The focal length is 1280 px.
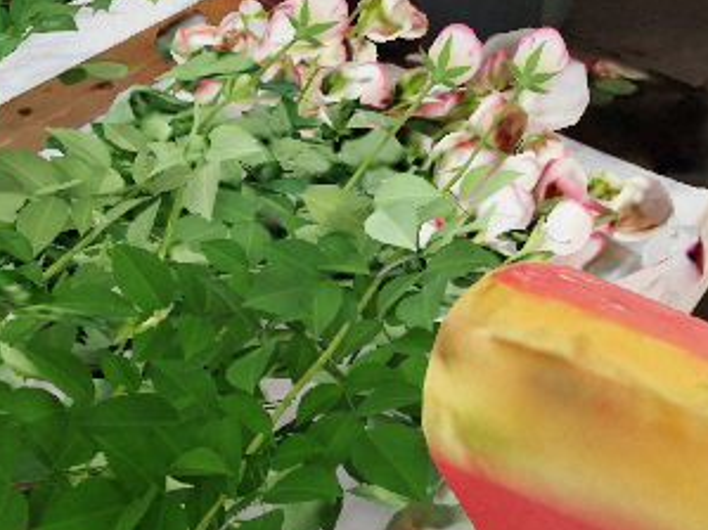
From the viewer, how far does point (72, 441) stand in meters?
0.667

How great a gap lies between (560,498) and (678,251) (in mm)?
273

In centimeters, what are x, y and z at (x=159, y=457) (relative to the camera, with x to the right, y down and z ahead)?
(-9.6, 9.6, 65.0)

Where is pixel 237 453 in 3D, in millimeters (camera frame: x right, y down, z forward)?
(-59, 95, 660)

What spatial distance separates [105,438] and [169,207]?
248 millimetres

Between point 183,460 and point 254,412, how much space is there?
0.171 feet

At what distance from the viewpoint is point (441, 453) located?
1.907 feet

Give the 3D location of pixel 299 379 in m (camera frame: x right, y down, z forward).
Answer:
(-0.031, 0.064, 0.731)

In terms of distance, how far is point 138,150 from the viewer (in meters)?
0.869

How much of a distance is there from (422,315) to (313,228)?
13.2 cm

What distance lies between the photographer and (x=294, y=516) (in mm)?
787

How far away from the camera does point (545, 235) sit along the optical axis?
945mm

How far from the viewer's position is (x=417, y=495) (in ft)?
2.083

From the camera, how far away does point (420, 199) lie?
0.797 metres

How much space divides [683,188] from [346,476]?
46.9 centimetres

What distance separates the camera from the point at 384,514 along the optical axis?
896 millimetres

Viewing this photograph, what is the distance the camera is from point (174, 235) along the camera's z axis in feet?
2.640
